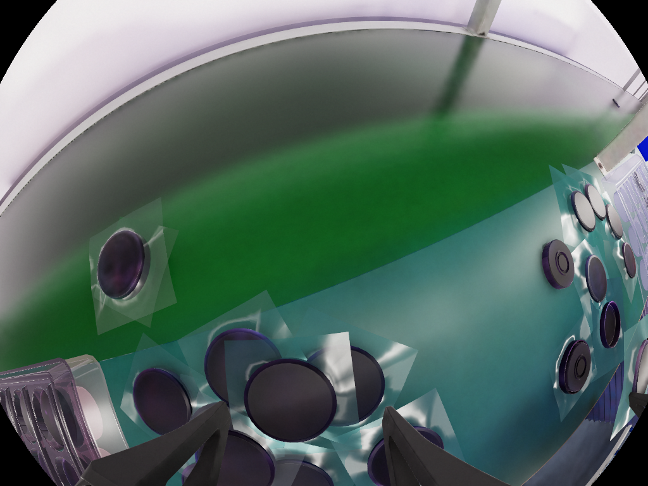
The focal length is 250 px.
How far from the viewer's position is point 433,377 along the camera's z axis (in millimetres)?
163

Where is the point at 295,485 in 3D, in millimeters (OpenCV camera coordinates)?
(-22, 183, 123)

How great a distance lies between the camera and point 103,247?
0.169 metres

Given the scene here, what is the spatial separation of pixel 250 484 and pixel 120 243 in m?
0.224

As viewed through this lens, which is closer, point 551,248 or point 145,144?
point 551,248

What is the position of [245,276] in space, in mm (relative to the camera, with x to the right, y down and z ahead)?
(-63, 27, 192)

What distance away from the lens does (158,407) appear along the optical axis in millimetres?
140

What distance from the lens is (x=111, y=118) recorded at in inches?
10.88

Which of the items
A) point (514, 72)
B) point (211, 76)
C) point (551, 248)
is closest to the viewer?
point (551, 248)

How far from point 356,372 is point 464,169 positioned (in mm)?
225

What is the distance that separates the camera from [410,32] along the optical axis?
352 mm

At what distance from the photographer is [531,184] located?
228 mm

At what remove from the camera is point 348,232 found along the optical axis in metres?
0.205

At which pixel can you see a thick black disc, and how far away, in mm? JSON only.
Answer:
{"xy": [560, 278], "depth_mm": 175}

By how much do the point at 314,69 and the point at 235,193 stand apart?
217 mm

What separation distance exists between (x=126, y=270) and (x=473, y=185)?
338 millimetres

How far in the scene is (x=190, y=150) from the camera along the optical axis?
23.8 cm

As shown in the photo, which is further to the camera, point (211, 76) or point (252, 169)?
point (211, 76)

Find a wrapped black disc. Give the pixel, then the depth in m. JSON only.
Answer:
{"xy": [563, 184], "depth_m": 0.225}
